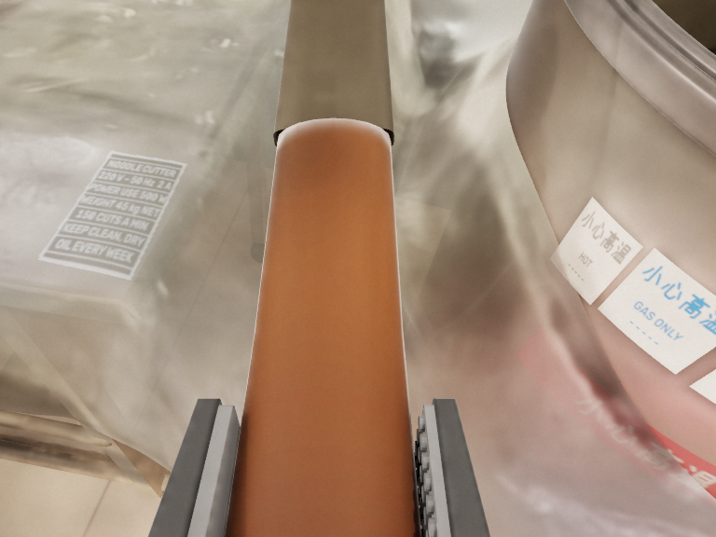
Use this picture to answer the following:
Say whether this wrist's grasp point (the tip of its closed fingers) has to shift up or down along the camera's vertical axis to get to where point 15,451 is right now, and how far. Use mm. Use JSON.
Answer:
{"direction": "down", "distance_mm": 234}

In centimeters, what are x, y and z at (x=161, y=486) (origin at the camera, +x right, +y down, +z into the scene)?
(-28.9, 32.0, 75.6)

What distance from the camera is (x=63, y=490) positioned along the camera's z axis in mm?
818

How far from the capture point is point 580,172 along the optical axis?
321 millimetres

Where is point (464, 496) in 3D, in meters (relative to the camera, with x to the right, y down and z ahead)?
(0.018, 0.039, 0.088)

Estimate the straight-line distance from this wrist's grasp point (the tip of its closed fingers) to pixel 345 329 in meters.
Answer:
0.02

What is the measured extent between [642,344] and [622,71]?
166 mm

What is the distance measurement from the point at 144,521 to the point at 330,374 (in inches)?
33.88

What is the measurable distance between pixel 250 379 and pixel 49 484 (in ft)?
2.98

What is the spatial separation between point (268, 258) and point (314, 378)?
0.04m

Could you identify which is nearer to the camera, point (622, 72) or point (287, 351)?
point (287, 351)

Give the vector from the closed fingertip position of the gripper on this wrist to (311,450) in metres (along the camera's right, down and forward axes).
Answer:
(-0.002, 0.000, -0.014)

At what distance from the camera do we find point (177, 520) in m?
0.09

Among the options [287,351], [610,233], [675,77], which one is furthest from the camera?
[610,233]

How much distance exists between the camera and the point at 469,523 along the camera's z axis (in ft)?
0.28

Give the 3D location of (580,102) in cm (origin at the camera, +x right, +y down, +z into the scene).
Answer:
(13.4, -10.0, 31.0)

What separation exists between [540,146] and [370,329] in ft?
0.95

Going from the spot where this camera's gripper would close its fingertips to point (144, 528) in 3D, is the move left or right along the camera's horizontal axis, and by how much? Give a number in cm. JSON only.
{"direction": "left", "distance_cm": 32.7}

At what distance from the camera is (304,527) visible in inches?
3.51

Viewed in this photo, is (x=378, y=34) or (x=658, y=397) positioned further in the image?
(x=658, y=397)

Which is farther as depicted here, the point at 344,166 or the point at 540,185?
the point at 540,185

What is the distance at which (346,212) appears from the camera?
0.13 m

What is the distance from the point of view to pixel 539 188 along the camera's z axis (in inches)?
14.26

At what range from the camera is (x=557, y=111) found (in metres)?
0.33

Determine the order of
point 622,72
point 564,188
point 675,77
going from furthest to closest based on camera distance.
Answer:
1. point 564,188
2. point 622,72
3. point 675,77

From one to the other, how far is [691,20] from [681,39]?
42.5 cm

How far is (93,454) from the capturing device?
0.85m
